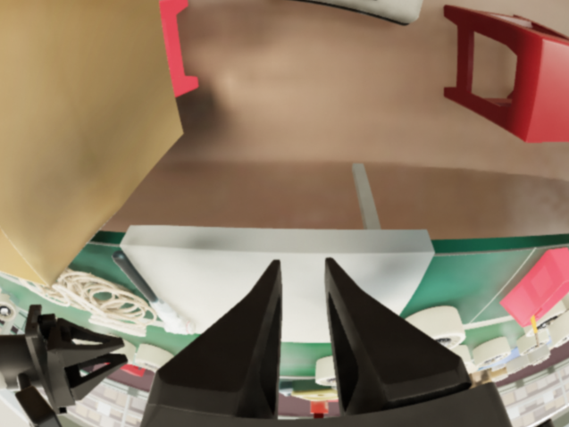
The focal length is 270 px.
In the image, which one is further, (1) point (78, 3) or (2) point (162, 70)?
(2) point (162, 70)

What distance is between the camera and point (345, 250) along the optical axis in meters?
0.364

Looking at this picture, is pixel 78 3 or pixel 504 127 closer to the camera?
pixel 78 3

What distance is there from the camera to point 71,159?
0.976 ft

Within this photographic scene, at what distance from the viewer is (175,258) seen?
0.399m

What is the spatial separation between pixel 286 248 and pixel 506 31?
2.457 feet

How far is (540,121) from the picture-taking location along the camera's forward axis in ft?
1.390

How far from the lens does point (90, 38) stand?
26.7 centimetres

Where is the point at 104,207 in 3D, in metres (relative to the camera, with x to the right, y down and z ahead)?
(-0.295, -0.008, 0.373)

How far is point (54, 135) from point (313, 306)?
1.639 feet

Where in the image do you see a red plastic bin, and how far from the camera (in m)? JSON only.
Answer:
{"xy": [526, 299], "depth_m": 0.382}

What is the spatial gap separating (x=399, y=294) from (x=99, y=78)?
0.610m

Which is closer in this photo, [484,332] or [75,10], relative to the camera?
[75,10]

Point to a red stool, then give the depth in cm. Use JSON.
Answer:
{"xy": [562, 71], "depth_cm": 32.2}

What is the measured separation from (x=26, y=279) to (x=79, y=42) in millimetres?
383

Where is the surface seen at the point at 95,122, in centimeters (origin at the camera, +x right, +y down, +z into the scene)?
(-28.8, -13.4, 32.2)

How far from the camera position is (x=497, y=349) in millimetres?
615

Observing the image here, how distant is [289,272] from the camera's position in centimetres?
39.6

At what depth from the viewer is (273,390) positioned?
0.083 metres
